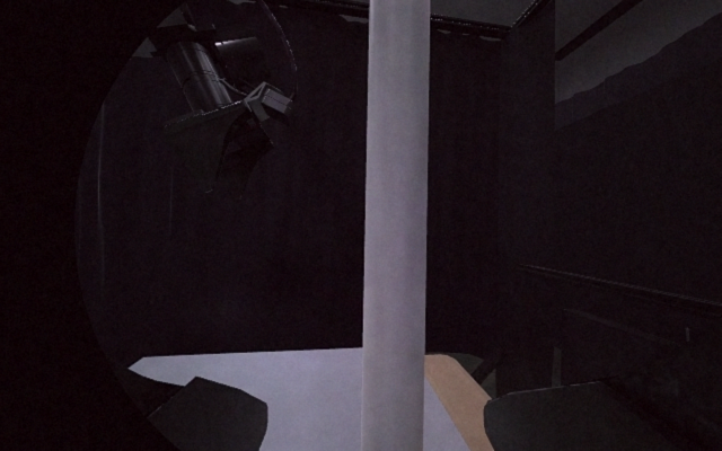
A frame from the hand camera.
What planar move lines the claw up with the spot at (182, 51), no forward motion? 247 millimetres left, then 306 millimetres up
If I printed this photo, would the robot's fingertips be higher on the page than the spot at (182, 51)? no
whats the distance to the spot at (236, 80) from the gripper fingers around 429 millimetres
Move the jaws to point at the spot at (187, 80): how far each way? 244 millimetres left, then 270 millimetres up
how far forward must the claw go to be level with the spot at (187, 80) around 216 millimetres
